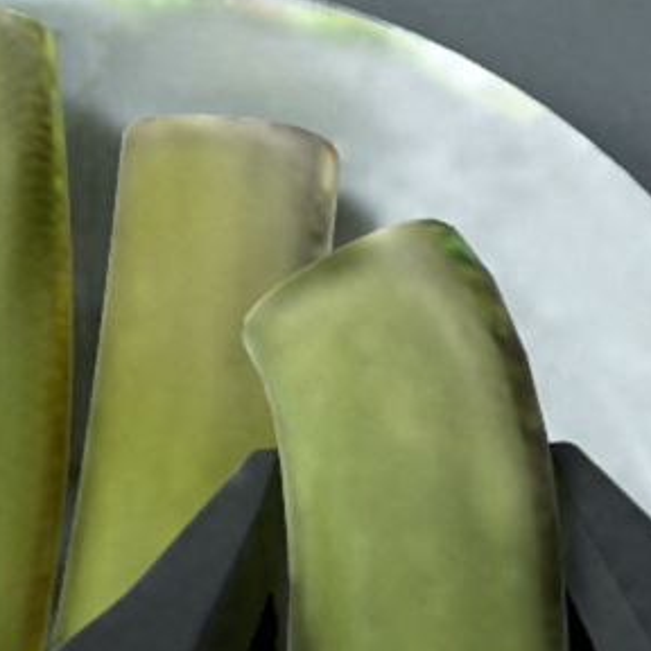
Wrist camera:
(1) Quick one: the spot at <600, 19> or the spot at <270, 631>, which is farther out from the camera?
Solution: The spot at <600, 19>.
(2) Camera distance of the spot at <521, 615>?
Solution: 88 mm.
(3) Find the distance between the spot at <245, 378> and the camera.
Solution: 131 mm.
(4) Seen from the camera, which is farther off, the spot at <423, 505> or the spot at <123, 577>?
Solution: The spot at <123, 577>.
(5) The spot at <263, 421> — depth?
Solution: 132 mm.
